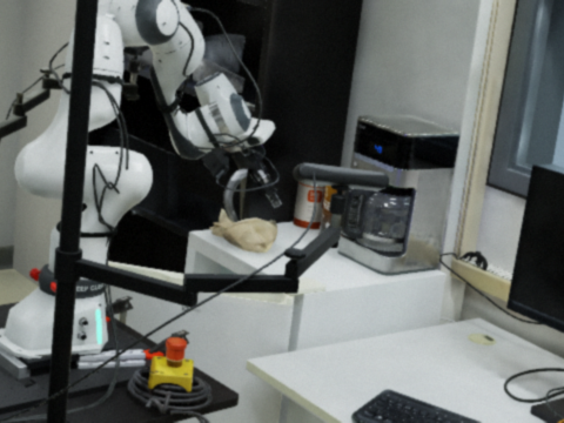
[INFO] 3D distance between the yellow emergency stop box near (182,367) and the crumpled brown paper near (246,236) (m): 0.79
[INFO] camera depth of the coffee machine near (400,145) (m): 2.87
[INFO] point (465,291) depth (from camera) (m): 3.21
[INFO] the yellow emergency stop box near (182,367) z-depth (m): 2.24
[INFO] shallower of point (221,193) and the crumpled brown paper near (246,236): crumpled brown paper near (246,236)
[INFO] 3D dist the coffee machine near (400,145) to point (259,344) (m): 0.59
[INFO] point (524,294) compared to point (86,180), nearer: point (86,180)
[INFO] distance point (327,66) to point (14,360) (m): 1.36
